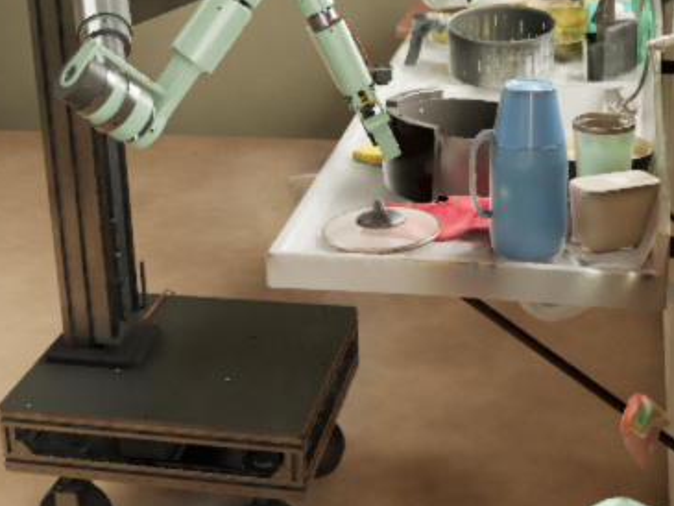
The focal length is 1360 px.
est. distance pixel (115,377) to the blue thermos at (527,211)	3.4 ft
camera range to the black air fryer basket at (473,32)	9.3 ft
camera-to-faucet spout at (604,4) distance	8.3 ft
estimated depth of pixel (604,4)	8.3 ft
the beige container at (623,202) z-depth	6.2 ft
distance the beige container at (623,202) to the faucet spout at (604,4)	2.4 ft
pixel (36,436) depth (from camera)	8.6 ft
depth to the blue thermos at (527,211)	6.1 ft
